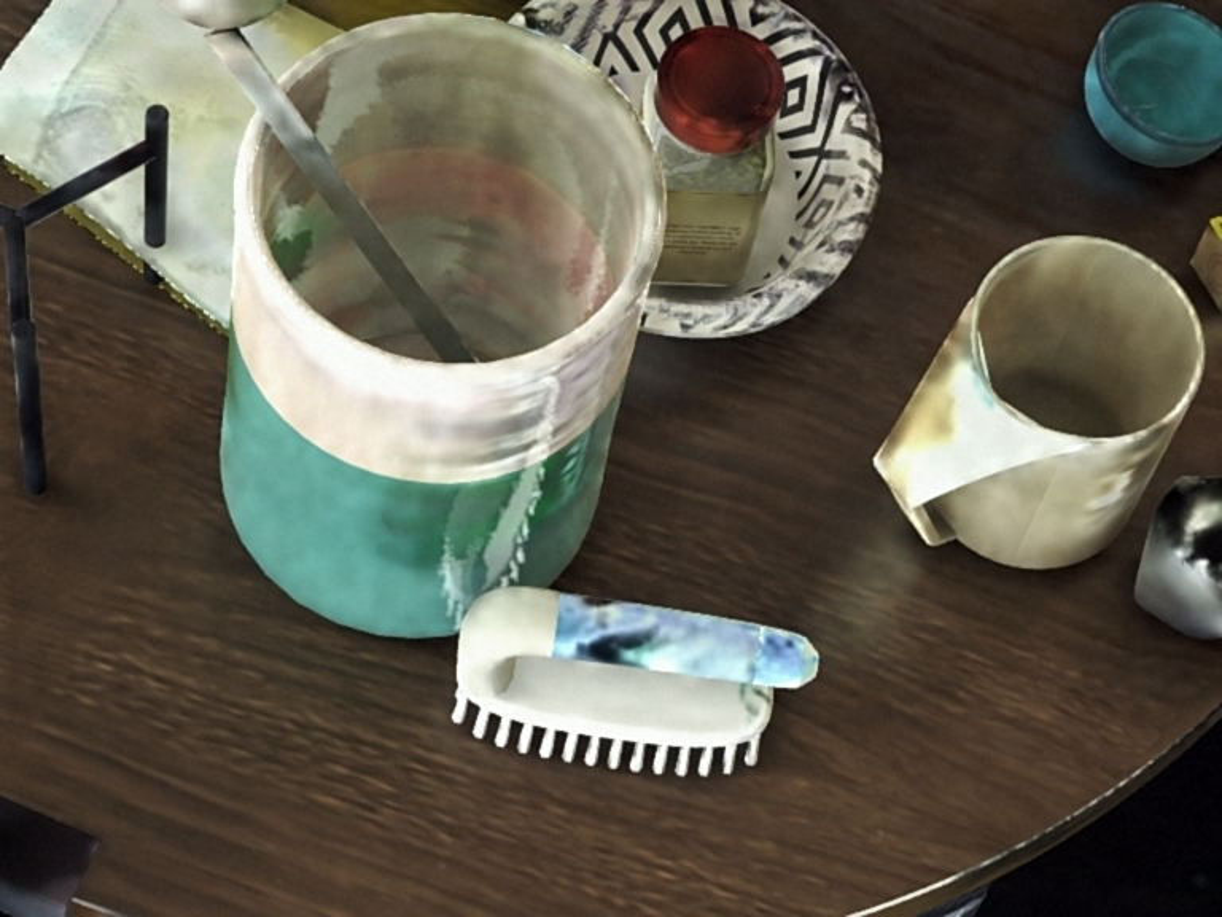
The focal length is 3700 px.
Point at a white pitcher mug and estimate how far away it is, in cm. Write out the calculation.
Location: (976, 462)
Opposite edges: (966, 545), (1143, 254)
Size in the image = sqrt((1143 - 966)^2 + (545 - 254)^2) = 341 px
Physical size ≈ 12.1 cm
Distance from the camera = focal length * physical size / size in the image = 3700 * 12.1 / 341 = 131.3 cm
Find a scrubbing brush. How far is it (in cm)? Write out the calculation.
Location: (589, 639)
Opposite edges: (458, 659), (771, 709)
Size in the image = sqrt((771 - 458)^2 + (709 - 659)^2) = 317 px
Physical size ≈ 10.8 cm
Distance from the camera = focal length * physical size / size in the image = 3700 * 10.8 / 317 = 126.1 cm
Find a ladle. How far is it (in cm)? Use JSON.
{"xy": [369, 236], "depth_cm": 115.7}
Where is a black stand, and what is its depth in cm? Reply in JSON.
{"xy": [19, 319], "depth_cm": 119.0}
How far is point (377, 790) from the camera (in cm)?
123.2
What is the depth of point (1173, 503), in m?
1.258
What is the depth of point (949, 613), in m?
1.285
